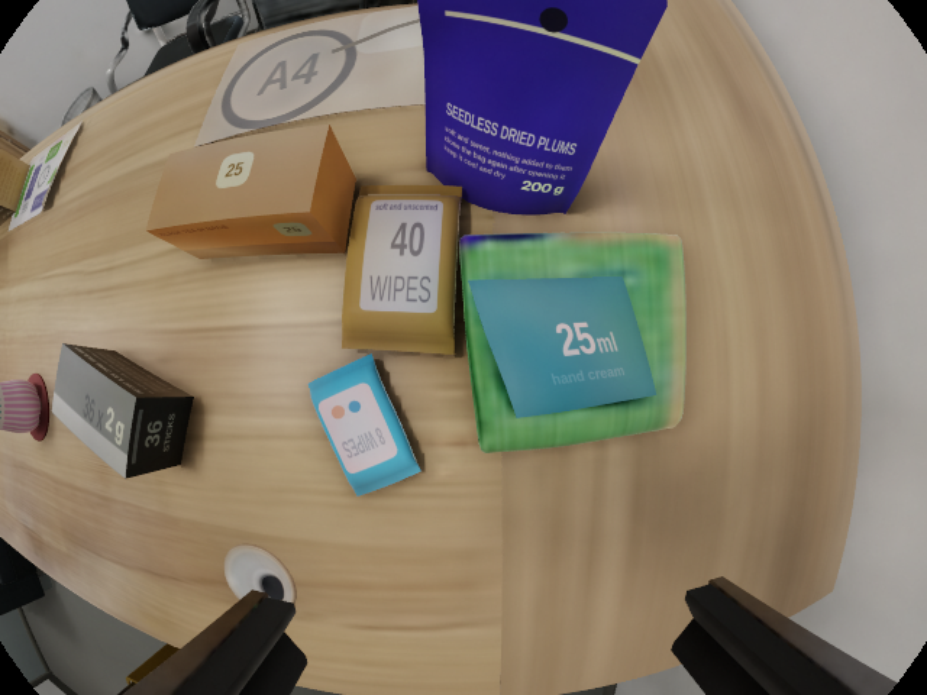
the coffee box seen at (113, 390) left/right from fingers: left: 276 millimetres
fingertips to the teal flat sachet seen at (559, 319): right: 57 millimetres; up: 101 millimetres; forward: 157 millimetres
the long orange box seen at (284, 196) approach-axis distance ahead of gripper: 112 millimetres
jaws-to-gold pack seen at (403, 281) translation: left: 48 millimetres; up: 127 millimetres; forward: 158 millimetres
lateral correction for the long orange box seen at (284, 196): left: 122 millimetres
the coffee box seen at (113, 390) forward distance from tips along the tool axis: 113 millimetres
